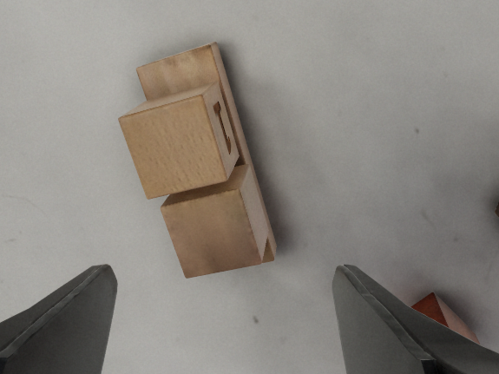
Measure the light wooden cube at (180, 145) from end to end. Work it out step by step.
True span: about 3.6 cm
Opposite edges: (166, 95), (193, 189)
Apparent span = sqrt((193 - 166)^2 + (189 - 95)^2) = 98 px
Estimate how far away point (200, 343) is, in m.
0.27
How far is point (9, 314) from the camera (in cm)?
27.7
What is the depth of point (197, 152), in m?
0.18
